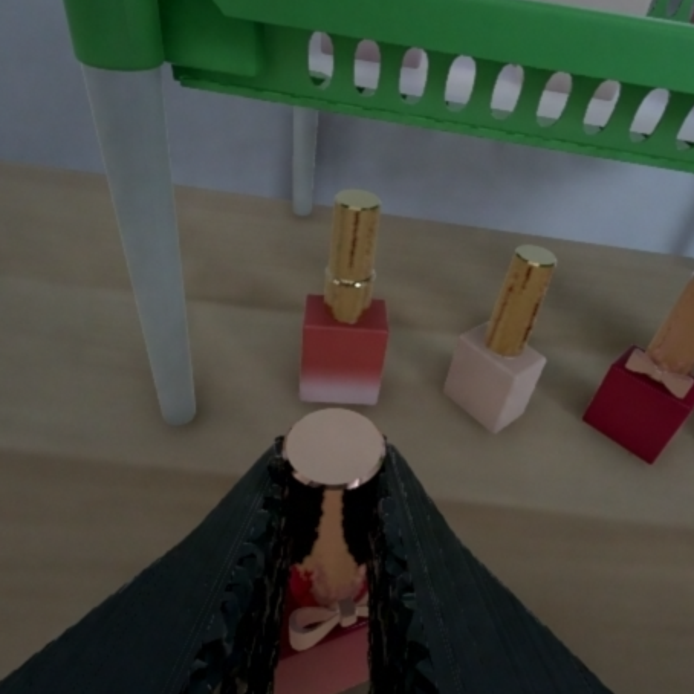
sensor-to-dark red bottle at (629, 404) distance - 189 millimeters
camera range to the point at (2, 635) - 137 millimeters
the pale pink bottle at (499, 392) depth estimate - 187 millimeters
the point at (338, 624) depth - 100 millimeters
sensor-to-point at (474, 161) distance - 316 millimeters
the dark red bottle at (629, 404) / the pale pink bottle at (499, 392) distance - 52 millimeters
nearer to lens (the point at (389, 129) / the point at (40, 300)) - The point at (40, 300)
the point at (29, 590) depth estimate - 145 millimeters
